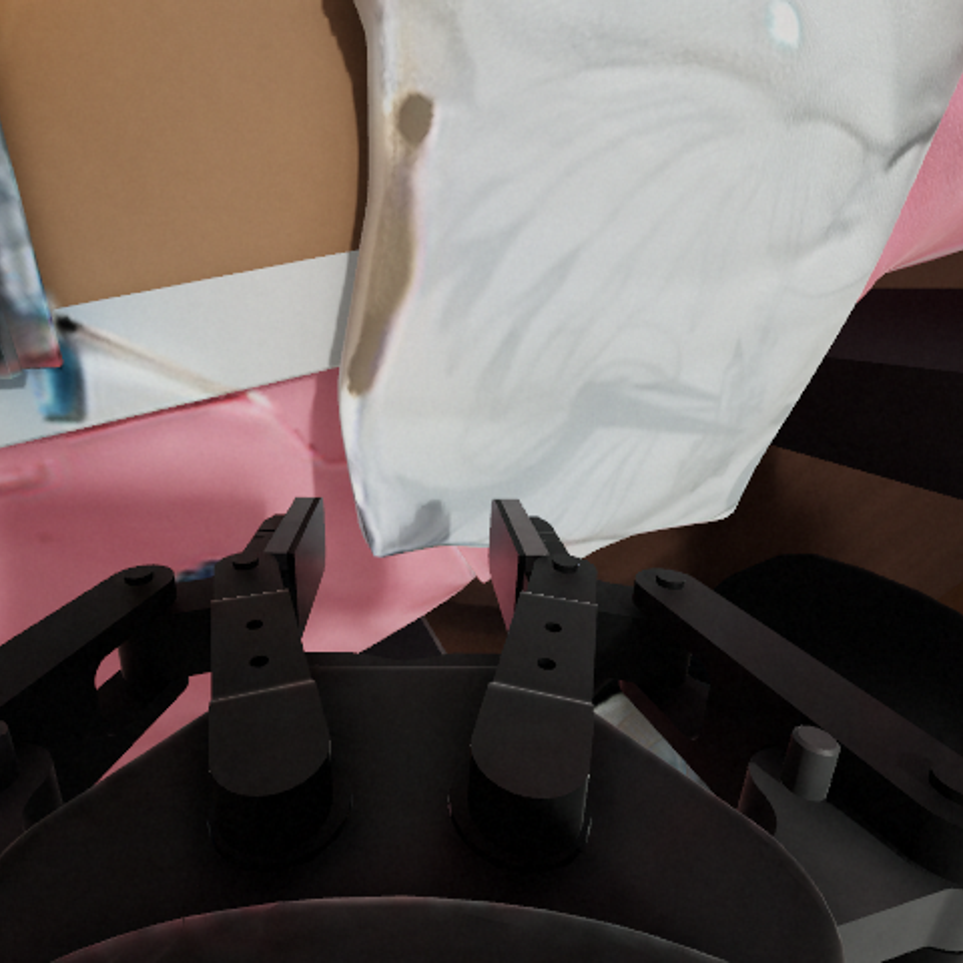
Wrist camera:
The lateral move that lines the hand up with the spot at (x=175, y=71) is 70 mm left.
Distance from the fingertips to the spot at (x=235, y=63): 154 mm.
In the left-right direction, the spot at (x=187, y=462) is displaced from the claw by 84 mm left.
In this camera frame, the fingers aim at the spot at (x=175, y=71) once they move up.
